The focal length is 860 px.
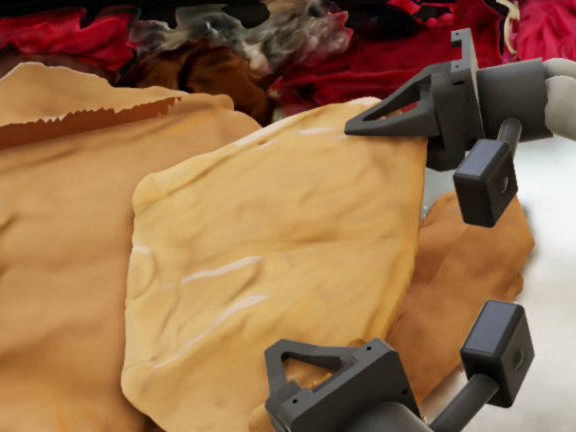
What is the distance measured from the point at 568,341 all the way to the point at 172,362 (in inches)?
13.03

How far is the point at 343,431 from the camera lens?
1.369 ft

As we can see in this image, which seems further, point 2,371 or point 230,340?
point 2,371

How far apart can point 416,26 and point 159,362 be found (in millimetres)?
549

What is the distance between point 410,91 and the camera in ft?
2.08

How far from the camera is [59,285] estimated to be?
1.998 feet

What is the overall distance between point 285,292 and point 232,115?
0.724 feet

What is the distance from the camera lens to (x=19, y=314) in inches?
23.36

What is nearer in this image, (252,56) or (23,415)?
(23,415)

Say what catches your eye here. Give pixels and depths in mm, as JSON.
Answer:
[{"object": "crumpled red cloth", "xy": [62, 22], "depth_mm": 909}]

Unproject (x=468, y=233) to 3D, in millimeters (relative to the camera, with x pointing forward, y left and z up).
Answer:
(735, -155, -15)

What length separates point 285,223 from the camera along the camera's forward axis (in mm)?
600

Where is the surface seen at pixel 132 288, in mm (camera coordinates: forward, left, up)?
(600, 109, -51)

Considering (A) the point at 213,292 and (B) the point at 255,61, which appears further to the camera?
(B) the point at 255,61

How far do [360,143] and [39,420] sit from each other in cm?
29.0

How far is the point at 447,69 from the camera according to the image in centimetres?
62.1

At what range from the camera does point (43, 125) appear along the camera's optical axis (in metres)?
0.69

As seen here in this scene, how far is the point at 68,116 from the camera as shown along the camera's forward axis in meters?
0.69
